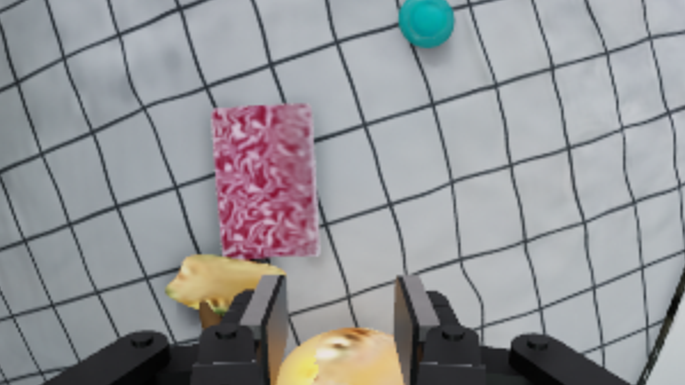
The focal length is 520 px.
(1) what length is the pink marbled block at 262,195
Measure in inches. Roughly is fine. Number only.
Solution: 3
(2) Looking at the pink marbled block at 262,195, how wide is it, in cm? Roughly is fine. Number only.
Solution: 6
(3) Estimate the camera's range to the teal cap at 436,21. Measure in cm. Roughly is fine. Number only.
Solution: 26
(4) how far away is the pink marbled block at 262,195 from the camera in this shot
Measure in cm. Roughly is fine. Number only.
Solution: 29
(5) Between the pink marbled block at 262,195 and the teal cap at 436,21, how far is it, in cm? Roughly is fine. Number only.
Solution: 13
